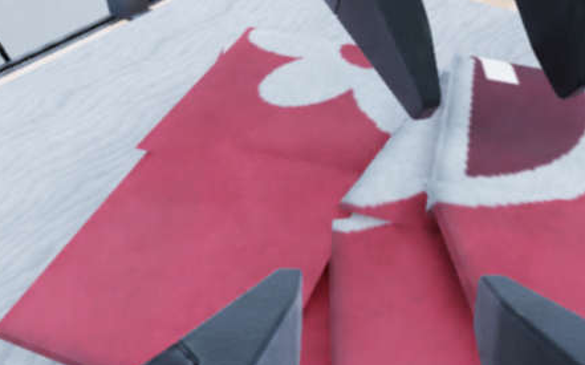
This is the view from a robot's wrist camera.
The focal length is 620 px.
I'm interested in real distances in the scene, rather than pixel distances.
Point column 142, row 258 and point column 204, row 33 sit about 0.216 meters from each other.
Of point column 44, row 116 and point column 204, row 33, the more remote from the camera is point column 204, row 33.
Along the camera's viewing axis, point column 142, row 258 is 0.178 meters out.
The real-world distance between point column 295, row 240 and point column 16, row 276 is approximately 0.114 meters.
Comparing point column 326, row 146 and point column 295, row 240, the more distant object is point column 326, row 146.
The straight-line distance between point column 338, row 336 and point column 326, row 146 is 0.075 meters.
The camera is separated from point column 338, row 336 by 0.152 meters.
